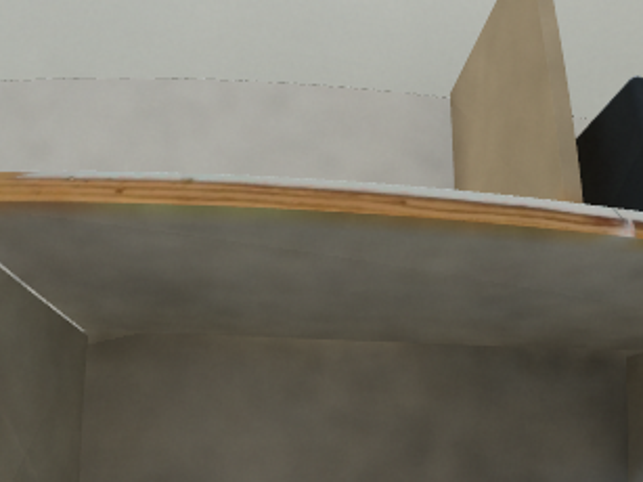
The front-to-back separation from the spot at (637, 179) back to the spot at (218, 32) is 14.6 inches.
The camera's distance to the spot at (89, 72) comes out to 29.8 inches.
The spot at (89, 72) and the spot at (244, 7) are 8.4 inches apart.
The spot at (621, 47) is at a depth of 33.5 inches.
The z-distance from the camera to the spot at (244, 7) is 31.8 inches.
